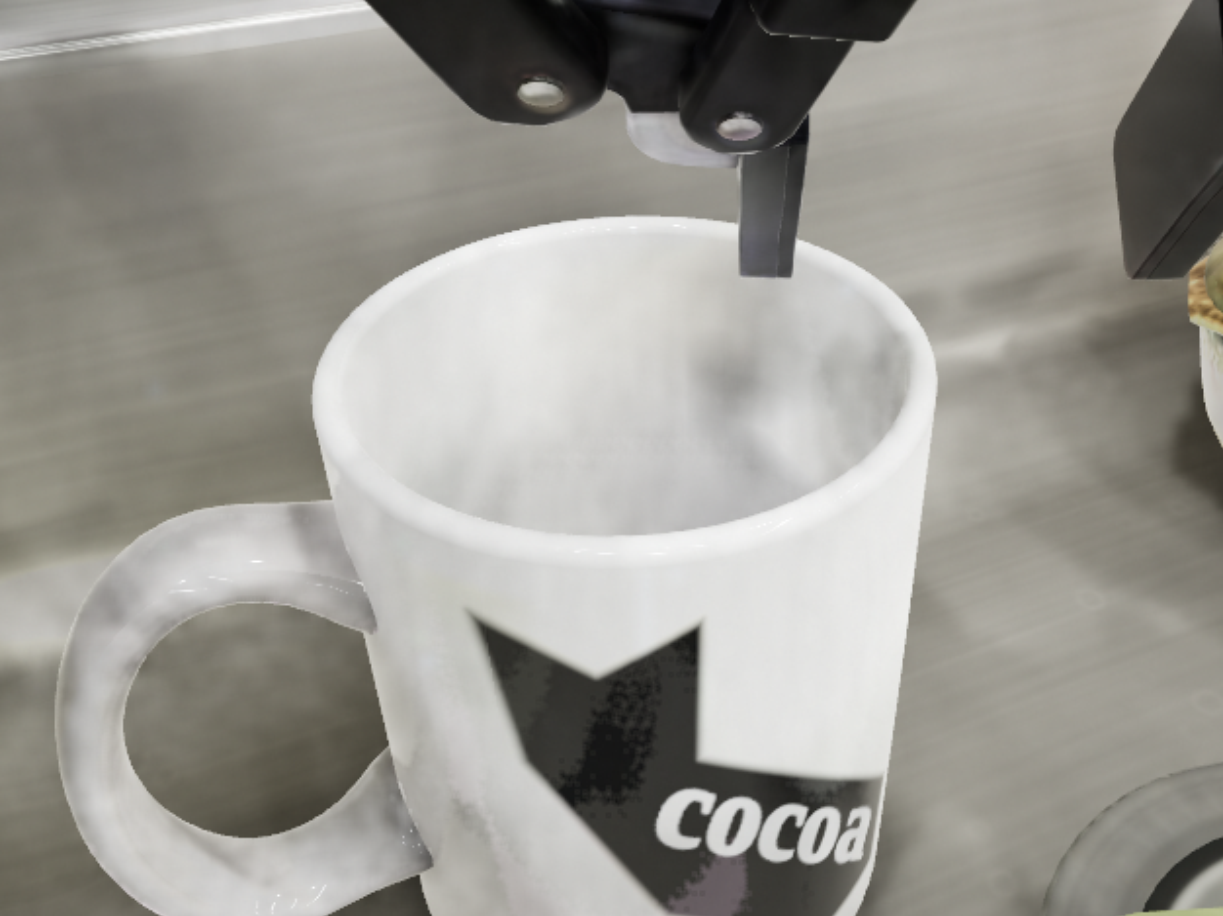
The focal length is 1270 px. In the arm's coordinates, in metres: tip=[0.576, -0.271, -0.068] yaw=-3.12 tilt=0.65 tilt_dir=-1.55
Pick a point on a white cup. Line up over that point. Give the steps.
White cup: at (647, 756)
Going straight down, the gripper lands at: (932, 355)
Offset right in the image ≈ -0.041 m
Offset up in the image ≈ -0.042 m
Image right, in the arm's axes = (cos(yaw), sin(yaw)) = (cos(-3.12), sin(-3.12)) = (-1.000, -0.022)
Image up, in the arm's axes = (-sin(yaw), cos(yaw)) = (0.022, -1.000)
Move = offset right × image right + offset up × image up = -0.041 × (-1.000, -0.022) + (-0.042) × (0.022, -1.000) = (0.040, 0.043) m
Goal = tip + move = (0.576, -0.271) + (0.040, 0.043) = (0.616, -0.228) m
Length of the move = √(0.040² + 0.043²) = 0.059 m
Already lined up (within 0.02 m)? 0.059 ≥ 0.02, so no
